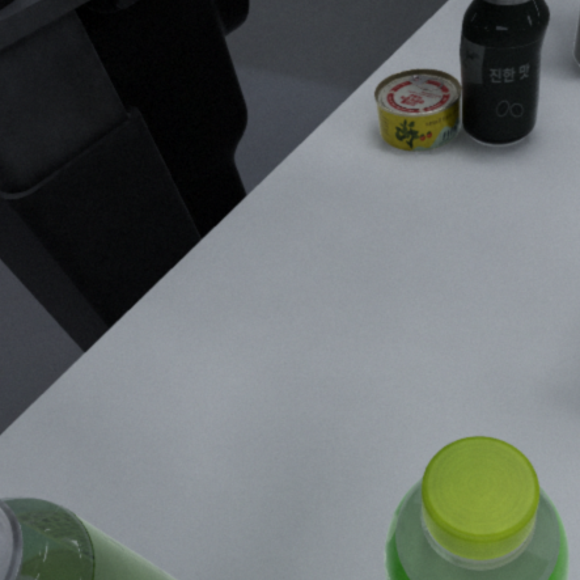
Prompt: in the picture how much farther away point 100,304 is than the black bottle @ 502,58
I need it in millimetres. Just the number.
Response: 215

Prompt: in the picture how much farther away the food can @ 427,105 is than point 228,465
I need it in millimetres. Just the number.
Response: 183

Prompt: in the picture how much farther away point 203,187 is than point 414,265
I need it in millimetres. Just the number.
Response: 421

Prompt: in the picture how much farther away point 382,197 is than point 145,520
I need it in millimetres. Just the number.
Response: 168

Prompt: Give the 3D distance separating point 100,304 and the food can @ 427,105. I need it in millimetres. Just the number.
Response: 394

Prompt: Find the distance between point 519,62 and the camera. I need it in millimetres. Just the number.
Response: 445

